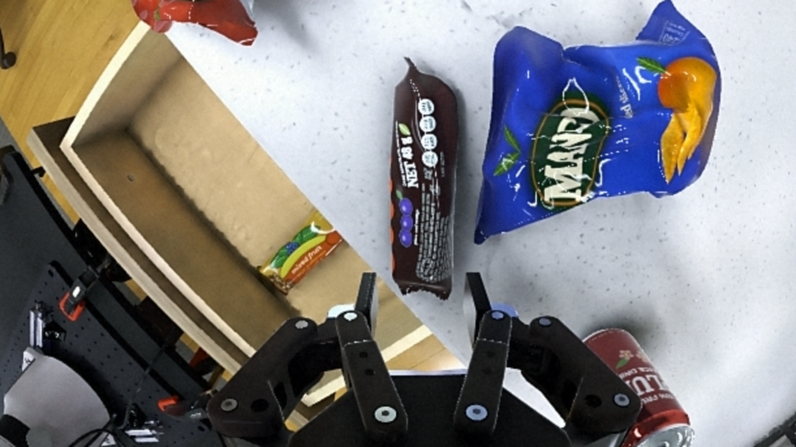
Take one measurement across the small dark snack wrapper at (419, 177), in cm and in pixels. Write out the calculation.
Real size ≈ 3.6 cm
Edge pixels: (389, 176), (455, 179)
Size in the image = √((455 − 389)² + (179 − 176)²) = 66 px
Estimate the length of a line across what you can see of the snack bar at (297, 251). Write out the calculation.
Real size ≈ 3.8 cm
Edge pixels: (287, 241), (313, 268)
Size in the image = √((313 − 287)² + (268 − 241)²) = 37 px
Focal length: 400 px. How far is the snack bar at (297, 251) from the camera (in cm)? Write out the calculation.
Distance = focal length × real size ÷ size in the image = 400 × 3.8 ÷ 37 = 41.1 cm
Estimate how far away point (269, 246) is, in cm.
41.1
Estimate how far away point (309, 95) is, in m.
0.21
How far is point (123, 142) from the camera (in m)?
0.34
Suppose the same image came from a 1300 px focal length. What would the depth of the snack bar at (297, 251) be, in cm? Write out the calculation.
Distance = focal length × real size ÷ size in the image = 1300 × 3.8 ÷ 37 = 133.5 cm
